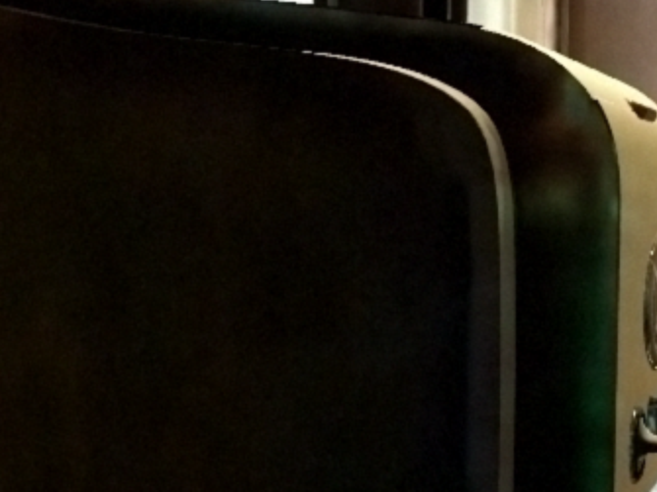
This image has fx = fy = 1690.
Prompt: distance from camera to the spot at pixel (6, 402)?
Response: 44.5 cm

Prompt: The spot at pixel (522, 193) to the spot at pixel (544, 73), how far?
Response: 3.0 cm

Prompt: So how far is the spot at pixel (371, 202) from the spot at pixel (6, 402)?
Response: 11.2 cm

Prompt: What distance is there between the spot at pixel (255, 273) and the spot at pixel (71, 447)?
Response: 6.9 cm

Prompt: The spot at pixel (255, 273) — depth?
Response: 42.2 cm

Prompt: Say the depth of the spot at pixel (42, 4).
Response: 45.9 cm

